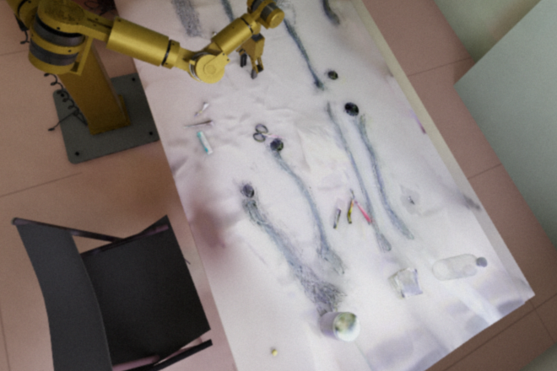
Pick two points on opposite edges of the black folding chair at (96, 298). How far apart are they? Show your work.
Real size ~ 50.0 cm
Edge pixels: (46, 311), (190, 275)
Apparent size = sqrt((190 - 46)**2 + (311 - 275)**2) = 148 px
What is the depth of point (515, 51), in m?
2.170
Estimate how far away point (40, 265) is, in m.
1.142
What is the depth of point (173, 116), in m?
1.336
